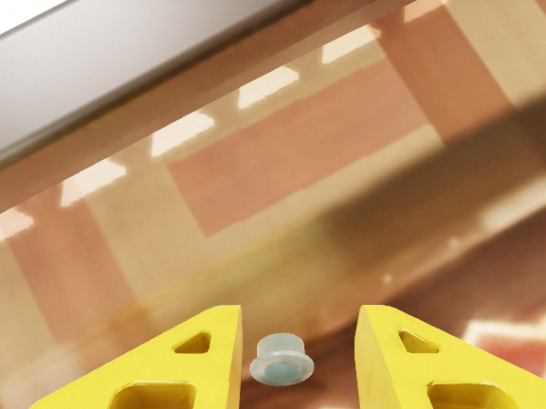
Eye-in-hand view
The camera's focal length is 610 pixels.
Estimate depth: the pale grey flanged sleeve located at (278, 352). Measure in millimeters. Answer: Roughly 120 mm.
Out of the point at (16, 202) and the point at (142, 67), which is closer in? Answer: Going with the point at (142, 67).
How far from the camera would you say the point at (180, 4) is in millimeters? Answer: Roughly 80 mm from the viewpoint.
